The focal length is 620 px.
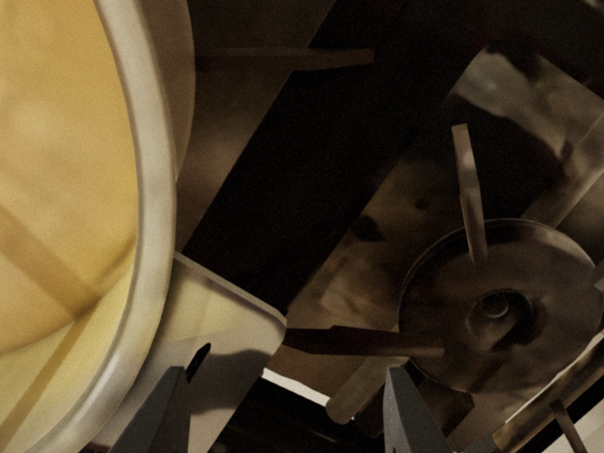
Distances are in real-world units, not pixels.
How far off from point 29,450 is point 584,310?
322 millimetres

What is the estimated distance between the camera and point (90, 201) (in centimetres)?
26.1

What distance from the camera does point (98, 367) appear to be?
0.200 metres

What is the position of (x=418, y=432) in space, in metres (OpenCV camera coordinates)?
(0.020, 0.034, 0.104)

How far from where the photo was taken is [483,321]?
16.54 inches

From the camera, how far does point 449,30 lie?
280 millimetres

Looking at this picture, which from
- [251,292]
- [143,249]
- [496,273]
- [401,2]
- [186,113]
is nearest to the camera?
[143,249]

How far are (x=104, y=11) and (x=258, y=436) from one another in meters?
0.317

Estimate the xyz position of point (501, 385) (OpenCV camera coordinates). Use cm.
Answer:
(13.4, 10.7, 41.8)

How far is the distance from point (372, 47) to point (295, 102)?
0.044 metres

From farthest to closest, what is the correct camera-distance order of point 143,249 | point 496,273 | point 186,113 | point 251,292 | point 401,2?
point 496,273 > point 251,292 > point 401,2 > point 186,113 > point 143,249

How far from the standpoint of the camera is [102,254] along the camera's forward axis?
0.273 meters

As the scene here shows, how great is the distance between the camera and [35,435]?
0.221 meters

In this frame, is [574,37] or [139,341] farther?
[574,37]

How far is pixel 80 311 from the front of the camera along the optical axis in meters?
0.288

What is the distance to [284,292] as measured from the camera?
1.142 feet

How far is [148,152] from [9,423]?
150 millimetres

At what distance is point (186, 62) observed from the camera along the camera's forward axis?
0.241 metres

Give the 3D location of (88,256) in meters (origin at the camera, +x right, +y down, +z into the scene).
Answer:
(-0.093, 0.013, 0.274)

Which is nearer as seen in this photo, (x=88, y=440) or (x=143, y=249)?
(x=143, y=249)

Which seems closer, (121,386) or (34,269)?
(121,386)

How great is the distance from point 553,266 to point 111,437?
27.1 cm

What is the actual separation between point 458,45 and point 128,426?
23.5 centimetres
